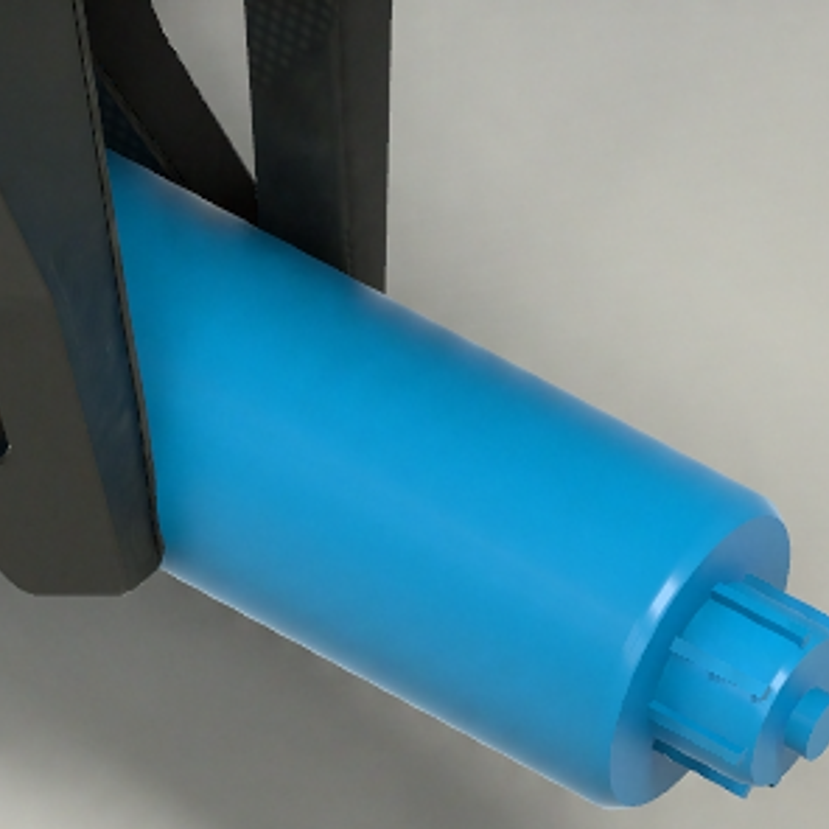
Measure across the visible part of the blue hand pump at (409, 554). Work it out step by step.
Real span ≈ 2.9 cm
Endpoints: (347, 672), (511, 361)
Span in pixels = √((511 − 347)² + (672 − 361)²) = 352 px
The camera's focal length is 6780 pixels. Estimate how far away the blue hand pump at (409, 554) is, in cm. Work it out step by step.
Depth = focal length × real span ÷ span in pixels = 6780 × 2.9 ÷ 352 = 55.9 cm
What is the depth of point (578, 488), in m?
0.56
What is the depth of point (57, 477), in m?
0.56
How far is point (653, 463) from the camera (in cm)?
55.9
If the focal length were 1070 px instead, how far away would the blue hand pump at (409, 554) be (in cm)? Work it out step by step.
Depth = focal length × real span ÷ span in pixels = 1070 × 2.9 ÷ 352 = 8.8 cm
